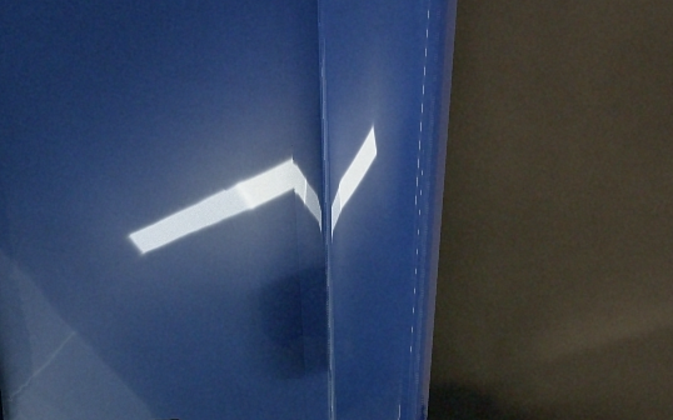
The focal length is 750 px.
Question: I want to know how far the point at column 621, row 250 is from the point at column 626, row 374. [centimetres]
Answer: That's roughly 2.5 centimetres.

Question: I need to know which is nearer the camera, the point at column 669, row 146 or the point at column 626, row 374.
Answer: The nearer one is the point at column 669, row 146.

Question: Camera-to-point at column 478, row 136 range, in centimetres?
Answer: It's about 11.2 centimetres away.

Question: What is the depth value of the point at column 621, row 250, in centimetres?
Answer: 11.3 centimetres from the camera.

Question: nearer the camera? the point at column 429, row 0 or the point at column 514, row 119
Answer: The nearer one is the point at column 429, row 0.

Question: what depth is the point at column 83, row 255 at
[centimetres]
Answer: That's 15.1 centimetres.

